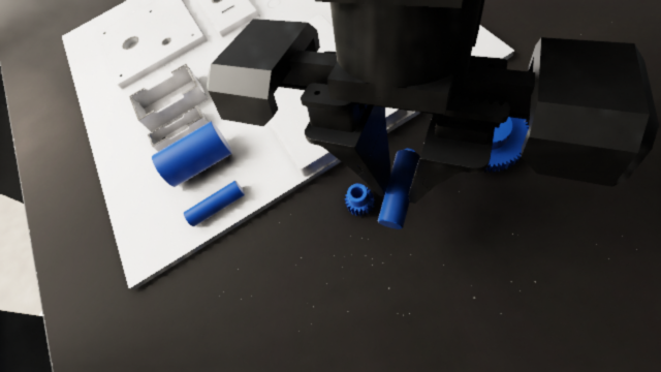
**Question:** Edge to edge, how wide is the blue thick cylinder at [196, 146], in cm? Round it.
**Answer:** 3 cm

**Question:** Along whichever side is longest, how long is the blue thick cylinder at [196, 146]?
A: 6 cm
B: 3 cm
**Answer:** A

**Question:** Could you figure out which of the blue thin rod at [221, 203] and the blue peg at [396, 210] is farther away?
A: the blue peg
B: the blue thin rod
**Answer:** B

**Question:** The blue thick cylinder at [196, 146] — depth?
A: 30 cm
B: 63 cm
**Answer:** A

